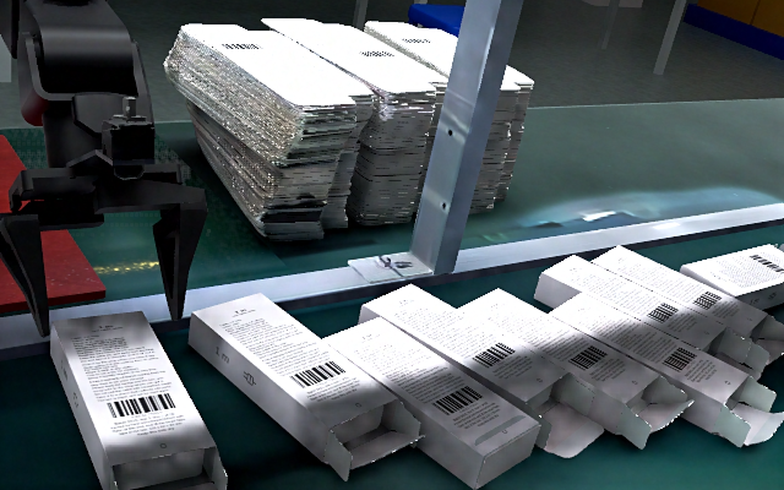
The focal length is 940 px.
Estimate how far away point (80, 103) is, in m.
0.603
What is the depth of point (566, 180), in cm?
114.9
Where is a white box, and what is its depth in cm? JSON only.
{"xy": [709, 333], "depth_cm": 80.2}
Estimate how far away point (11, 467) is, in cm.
55.1
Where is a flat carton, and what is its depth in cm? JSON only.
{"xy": [271, 53], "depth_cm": 89.3}
